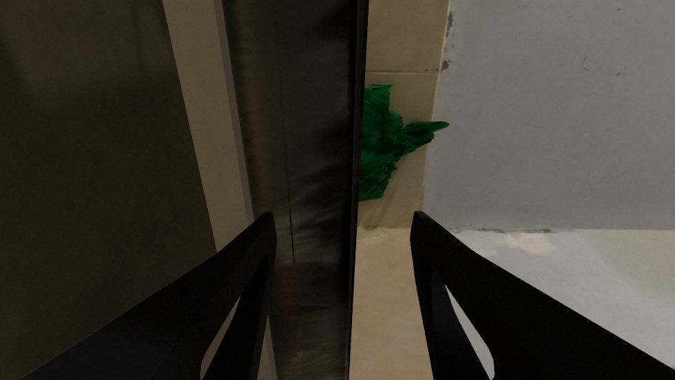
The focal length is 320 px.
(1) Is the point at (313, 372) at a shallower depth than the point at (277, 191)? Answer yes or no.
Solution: no
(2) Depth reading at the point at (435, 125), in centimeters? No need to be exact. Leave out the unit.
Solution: 60
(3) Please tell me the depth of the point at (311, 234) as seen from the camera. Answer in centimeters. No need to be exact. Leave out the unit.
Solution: 14
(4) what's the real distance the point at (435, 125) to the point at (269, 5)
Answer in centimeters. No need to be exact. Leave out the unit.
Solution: 54
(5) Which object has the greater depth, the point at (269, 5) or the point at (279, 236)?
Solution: point at (279, 236)
